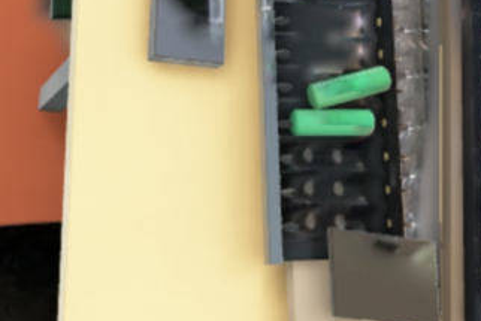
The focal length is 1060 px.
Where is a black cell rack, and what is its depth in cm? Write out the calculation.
Location: (354, 270)
Endpoints: (260, 125), (398, 116)
Apparent span = √((398 − 260)² + (125 − 116)²) = 138 px
Physical span ≈ 10.8 cm
Distance = focal length × physical span / apparent span = 1060 × 10.8 / 138 = 83.0 cm
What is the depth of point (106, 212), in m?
0.780
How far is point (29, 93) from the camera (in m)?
1.265
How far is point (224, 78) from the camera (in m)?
0.826
